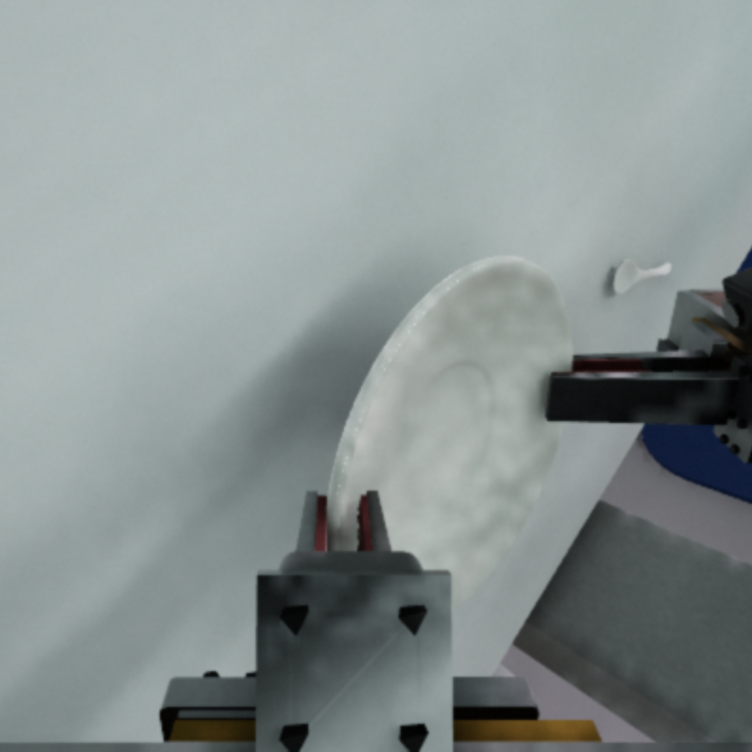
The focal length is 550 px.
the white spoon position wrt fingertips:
Right: 20.3 cm, up: 3.0 cm and forward: 24.3 cm
